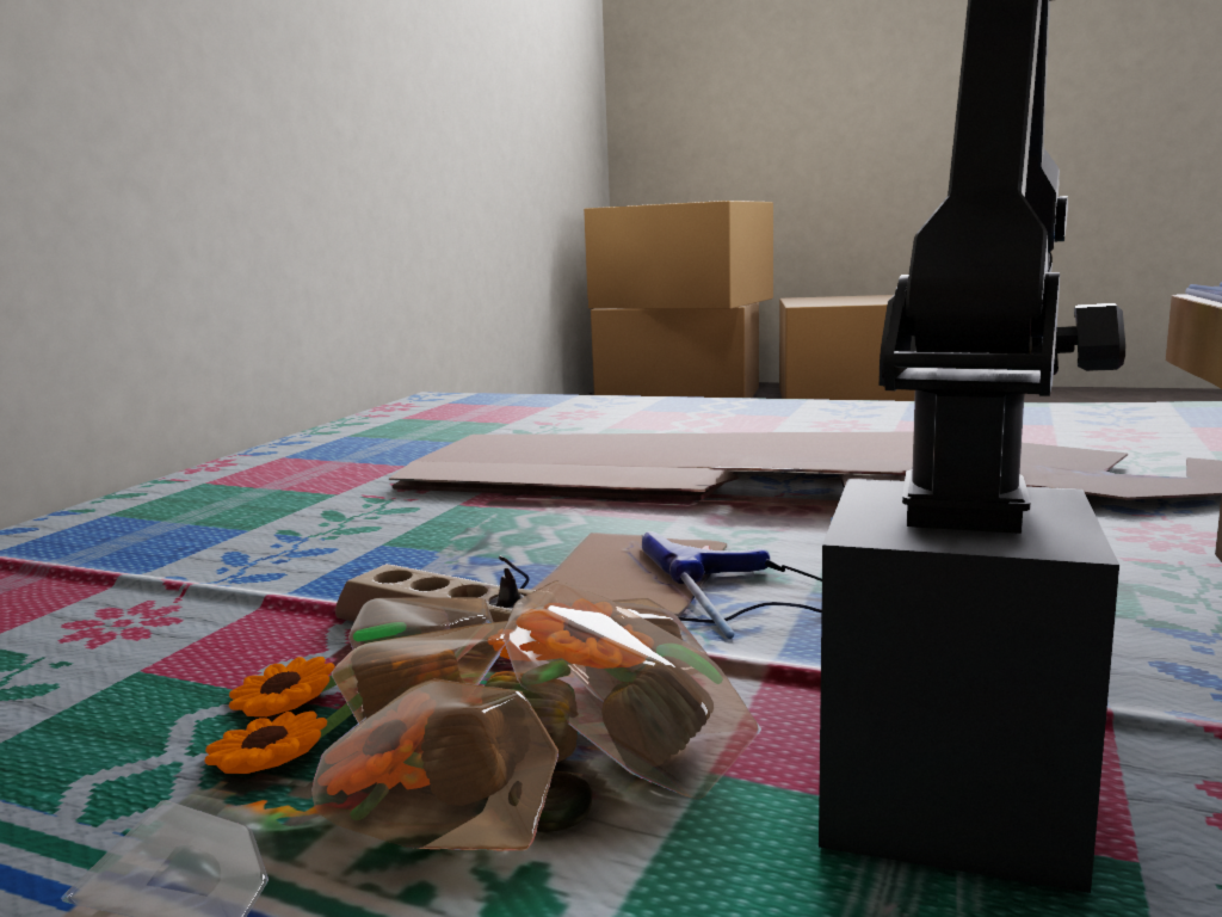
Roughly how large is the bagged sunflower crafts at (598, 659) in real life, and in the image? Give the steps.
Physical span ≈ 18.5 cm
Edges: (522, 598), (732, 765)
Span in pixels = √((732 − 522)² + (765 − 598)²) = 268 px
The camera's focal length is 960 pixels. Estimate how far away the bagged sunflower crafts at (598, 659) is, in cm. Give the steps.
Distance = focal length × physical span / span in pixels = 960 × 18.5 / 268 = 66.3 cm
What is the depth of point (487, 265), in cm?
265.6
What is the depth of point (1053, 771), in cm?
49.2
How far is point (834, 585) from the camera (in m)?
0.51
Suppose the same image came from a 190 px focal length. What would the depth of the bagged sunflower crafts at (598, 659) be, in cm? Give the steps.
Distance = focal length × physical span / span in pixels = 190 × 18.5 / 268 = 13.1 cm
